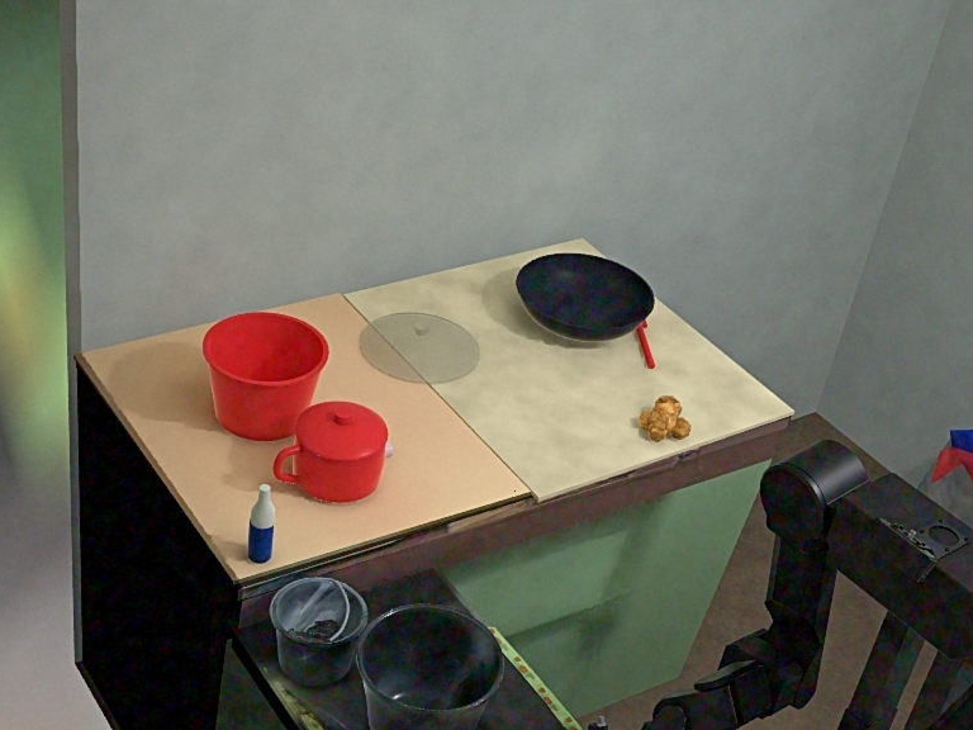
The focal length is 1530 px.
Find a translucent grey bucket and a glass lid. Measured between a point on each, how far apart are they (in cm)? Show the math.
Translucent grey bucket: pixel (323, 592), depth ≈ 258.4 cm
Glass lid: pixel (398, 336), depth ≈ 314.4 cm
Difference across the image ≈ 46.0 cm
Depth difference = 314.4 - 258.4 = 56.0 cm
Straight-line distance = √(difference across the image² + depth difference²) = √(46.0² + 56.0²) = 72.5 cm
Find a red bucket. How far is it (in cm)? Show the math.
Position in the image: (274, 375)
Edges: (266, 311), (266, 440)
Apparent size = 440 - 311 = 129 px
Actual size ≈ 25.7 cm
Distance from the camera = focal length · actual size / apparent size = 1530 · 25.7 / 129 = 304.8 cm
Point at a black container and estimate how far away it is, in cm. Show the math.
Position in the image: (407, 687)
Edges: (357, 666), (504, 666)
Apparent size = 504 - 357 = 147 px
Actual size ≈ 23.1 cm
Distance from the camera = focal length · actual size / apparent size = 1530 · 23.1 / 147 = 240.4 cm
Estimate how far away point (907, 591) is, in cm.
206.3
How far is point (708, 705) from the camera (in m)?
2.192
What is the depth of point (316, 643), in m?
2.557
